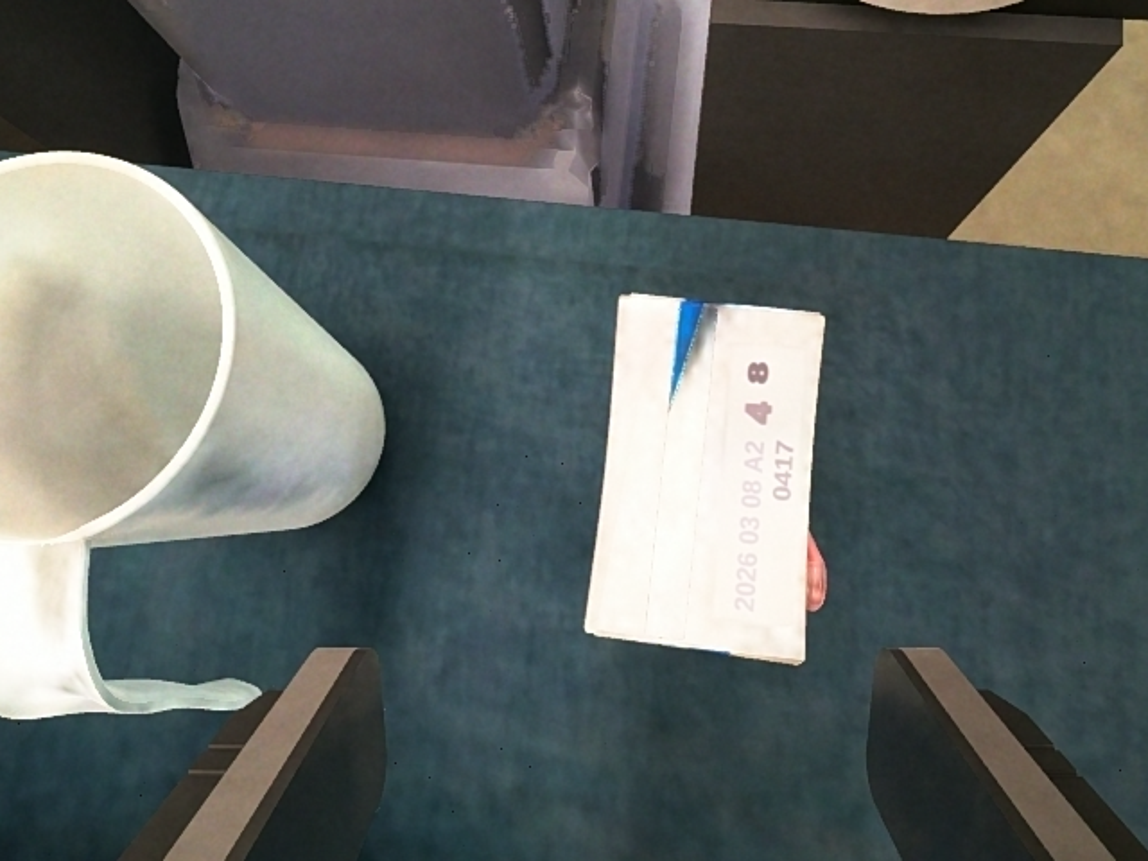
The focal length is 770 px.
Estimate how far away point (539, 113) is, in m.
0.428
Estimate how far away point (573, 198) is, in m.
0.462
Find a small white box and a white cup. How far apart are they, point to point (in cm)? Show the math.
Small white box: at (707, 515), depth ≈ 13.9 cm
White cup: at (205, 418), depth ≈ 14.3 cm
Offset in the image plane ≈ 9.4 cm
Depth offset = 14.3 - 13.9 = 0.4 cm
Straight-line distance = √(offset in the image plane² + depth offset²) = √(9.4² + 0.4²) = 9.4 cm
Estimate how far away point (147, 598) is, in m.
0.250
